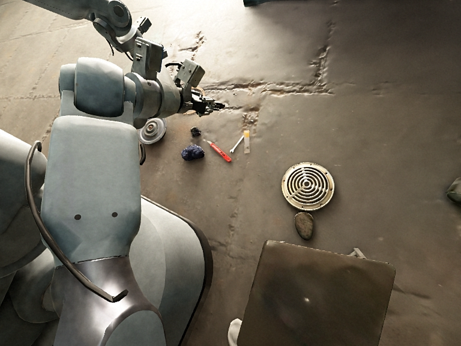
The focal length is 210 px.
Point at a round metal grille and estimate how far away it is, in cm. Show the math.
Position in the image: (329, 178)
Opposite edges: (307, 162), (307, 211)
Size in the image = 211 − 162 = 49 px
True size ≈ 14.9 cm
Depth = focal length × true size / size in the image = 210 × 14.9 / 49 = 63.9 cm
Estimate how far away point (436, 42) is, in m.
0.658
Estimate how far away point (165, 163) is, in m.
0.822
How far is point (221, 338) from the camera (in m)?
0.558
